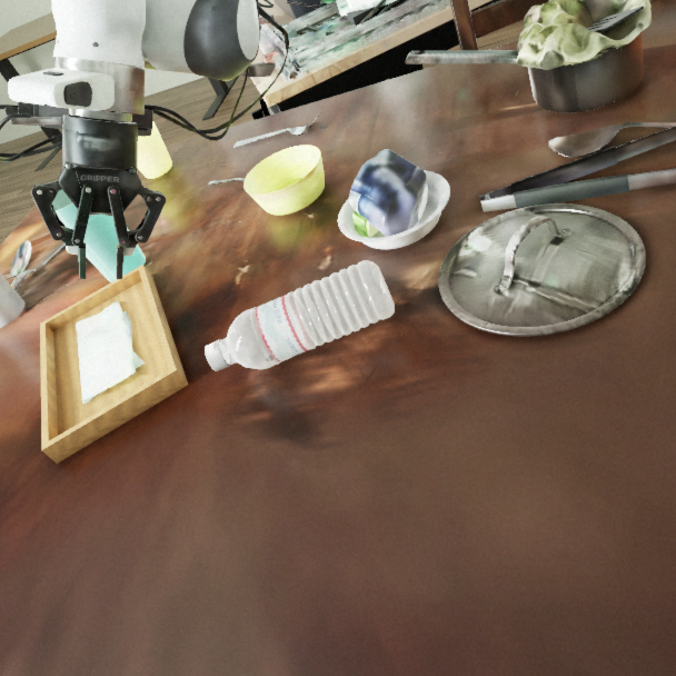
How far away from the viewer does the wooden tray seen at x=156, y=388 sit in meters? 0.663 m
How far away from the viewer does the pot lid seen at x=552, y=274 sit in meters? 0.577 m
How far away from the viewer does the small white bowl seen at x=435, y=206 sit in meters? 0.728 m
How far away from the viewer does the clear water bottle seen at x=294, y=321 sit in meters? 0.600 m
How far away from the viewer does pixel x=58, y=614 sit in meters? 0.528 m
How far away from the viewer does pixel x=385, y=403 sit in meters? 0.556 m
